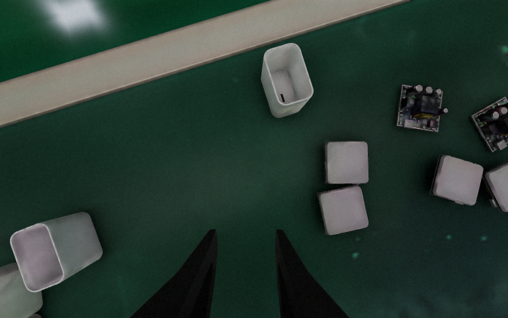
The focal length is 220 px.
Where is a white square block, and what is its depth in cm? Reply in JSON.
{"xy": [343, 208], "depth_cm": 18.3}
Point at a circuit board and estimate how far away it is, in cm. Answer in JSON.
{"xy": [412, 114], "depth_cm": 20.2}
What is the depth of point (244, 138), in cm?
20.4
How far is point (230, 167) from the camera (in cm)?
20.3
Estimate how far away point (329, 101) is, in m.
0.21
